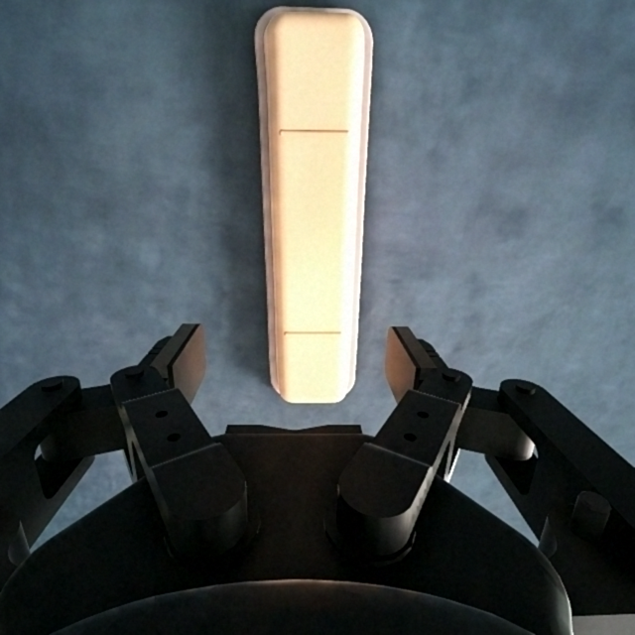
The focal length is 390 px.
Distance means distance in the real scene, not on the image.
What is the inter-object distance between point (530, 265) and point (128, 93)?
0.754 feet

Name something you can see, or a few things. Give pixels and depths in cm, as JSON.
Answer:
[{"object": "beige long case", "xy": [317, 262], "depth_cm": 19.8}]

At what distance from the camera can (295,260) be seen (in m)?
0.198

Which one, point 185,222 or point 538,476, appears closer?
point 538,476

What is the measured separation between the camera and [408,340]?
137 mm

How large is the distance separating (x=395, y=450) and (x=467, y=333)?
0.184 metres

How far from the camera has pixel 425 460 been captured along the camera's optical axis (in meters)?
0.071

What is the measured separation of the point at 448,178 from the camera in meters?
0.207

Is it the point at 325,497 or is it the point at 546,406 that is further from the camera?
the point at 546,406

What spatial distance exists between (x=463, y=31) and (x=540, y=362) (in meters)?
0.189

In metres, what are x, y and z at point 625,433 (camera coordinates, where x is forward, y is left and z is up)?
(0.270, -0.212, -0.079)

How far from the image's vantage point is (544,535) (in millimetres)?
76

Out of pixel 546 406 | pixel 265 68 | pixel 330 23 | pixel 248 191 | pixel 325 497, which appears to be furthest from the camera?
pixel 248 191

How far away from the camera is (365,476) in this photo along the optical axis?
6.4cm

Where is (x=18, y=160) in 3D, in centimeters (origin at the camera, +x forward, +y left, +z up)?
(20.0, 15.2, 8.0)

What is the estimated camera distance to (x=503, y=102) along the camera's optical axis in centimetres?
19.4

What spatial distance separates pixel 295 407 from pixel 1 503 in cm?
18.9

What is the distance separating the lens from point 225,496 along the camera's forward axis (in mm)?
59
